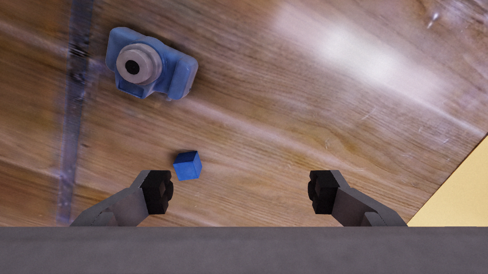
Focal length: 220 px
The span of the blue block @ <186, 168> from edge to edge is 0.04 m.
